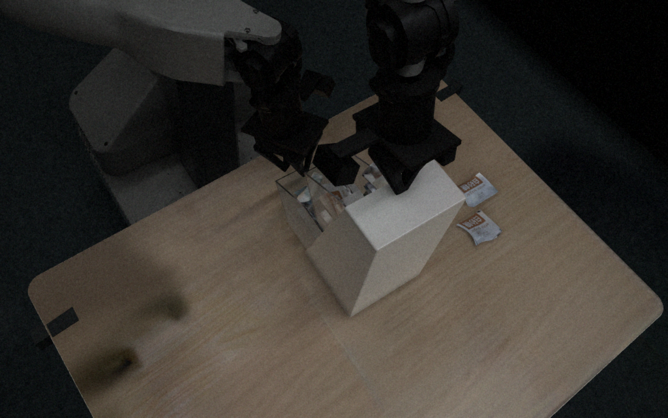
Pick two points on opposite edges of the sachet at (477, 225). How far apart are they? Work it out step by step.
Actual size ≈ 5.1 cm
Endpoints: (469, 217), (491, 240)
Size in the image = √((491 − 469)² + (240 − 217)²) = 32 px
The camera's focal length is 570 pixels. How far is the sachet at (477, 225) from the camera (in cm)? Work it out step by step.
Distance = focal length × actual size / size in the image = 570 × 5.1 / 32 = 90.8 cm
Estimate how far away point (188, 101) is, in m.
1.175
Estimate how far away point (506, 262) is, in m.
0.933
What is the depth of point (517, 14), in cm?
203.3
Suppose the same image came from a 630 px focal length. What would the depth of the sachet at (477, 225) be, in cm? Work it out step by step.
Distance = focal length × actual size / size in the image = 630 × 5.1 / 32 = 100.4 cm
